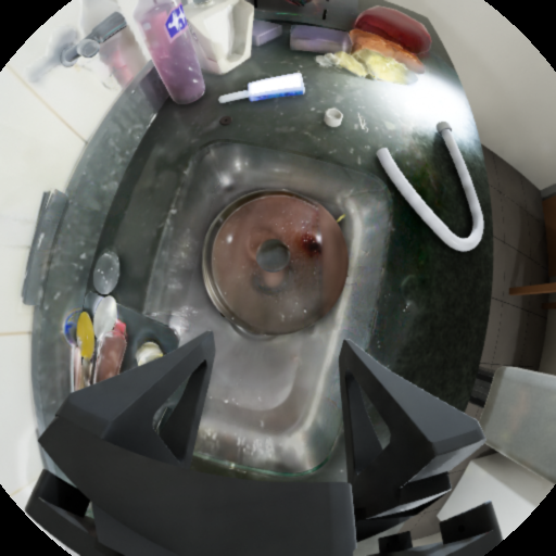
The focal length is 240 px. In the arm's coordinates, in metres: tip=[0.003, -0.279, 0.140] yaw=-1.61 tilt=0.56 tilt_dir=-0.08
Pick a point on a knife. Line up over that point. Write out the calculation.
Knife: at (113, 351)
Going straight down, the gripper lands at: (276, 316)
Error right in the picture ≈ -0.189 m
Error up in the picture ≈ -0.052 m
Picture right, in the arm's axes = (cos(yaw), sin(yaw)) = (cos(-1.61), sin(-1.61)) = (-0.039, -0.999)
Picture up, in the arm's axes = (-sin(yaw), cos(yaw)) = (0.999, -0.039)
Move = error right × picture right + error up × picture up = -0.189 × (-0.039, -0.999) + (-0.052) × (0.999, -0.039) = (-0.045, 0.191) m
Goal = tip + move = (0.003, -0.279) + (-0.045, 0.191) = (-0.042, -0.088) m
Length of the move = √((-0.045)² + 0.191²) = 0.196 m
Lined up to begin with (within 0.02 m)? 0.196 ≥ 0.02, so no
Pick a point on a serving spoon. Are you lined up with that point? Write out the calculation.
Serving spoon: at (104, 316)
Going straight down, the gripper lands at: (276, 316)
Error right in the picture ≈ -0.221 m
Error up in the picture ≈ -0.016 m
Picture right, in the arm's axes = (cos(yaw), sin(yaw)) = (cos(-1.61), sin(-1.61)) = (-0.039, -0.999)
Picture up, in the arm's axes = (-sin(yaw), cos(yaw)) = (0.999, -0.039)
Move = error right × picture right + error up × picture up = -0.221 × (-0.039, -0.999) + (-0.016) × (0.999, -0.039) = (-0.007, 0.221) m
Goal = tip + move = (0.003, -0.279) + (-0.007, 0.221) = (-0.004, -0.058) m
Length of the move = √((-0.007)² + 0.221²) = 0.221 m
Lined up (within 0.02 m)? 0.221 ≥ 0.02, so no
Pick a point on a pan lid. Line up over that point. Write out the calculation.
Pan lid: at (295, 267)
Going straight down, the gripper lands at: (276, 316)
Error right in the picture ≈ 0.022 m
Error up in the picture ≈ 0.073 m
Picture right, in the arm's axes = (cos(yaw), sin(yaw)) = (cos(-1.61), sin(-1.61)) = (-0.039, -0.999)
Picture up, in the arm's axes = (-sin(yaw), cos(yaw)) = (0.999, -0.039)
Move = error right × picture right + error up × picture up = 0.022 × (-0.039, -0.999) + 0.073 × (0.999, -0.039) = (0.072, -0.025) m
Goal = tip + move = (0.003, -0.279) + (0.072, -0.025) = (0.075, -0.304) m
Length of the move = √(0.072² + (-0.025)²) = 0.076 m
Lined up to begin with (within 0.02 m)? 0.076 ≥ 0.02, so no
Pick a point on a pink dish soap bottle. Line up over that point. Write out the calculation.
Pink dish soap bottle: at (166, 46)
Going straight down, the gripper lands at: (276, 316)
Error right in the picture ≈ -0.154 m
Error up in the picture ≈ 0.311 m
Picture right, in the arm's axes = (cos(yaw), sin(yaw)) = (cos(-1.61), sin(-1.61)) = (-0.039, -0.999)
Picture up, in the arm's axes = (-sin(yaw), cos(yaw)) = (0.999, -0.039)
Move = error right × picture right + error up × picture up = -0.154 × (-0.039, -0.999) + 0.311 × (0.999, -0.039) = (0.317, 0.142) m
Goal = tip + move = (0.003, -0.279) + (0.317, 0.142) = (0.320, -0.137) m
Length of the move = √(0.317² + 0.142²) = 0.347 m
Lined up to begin with (within 0.02 m)? 0.347 ≥ 0.02, so no
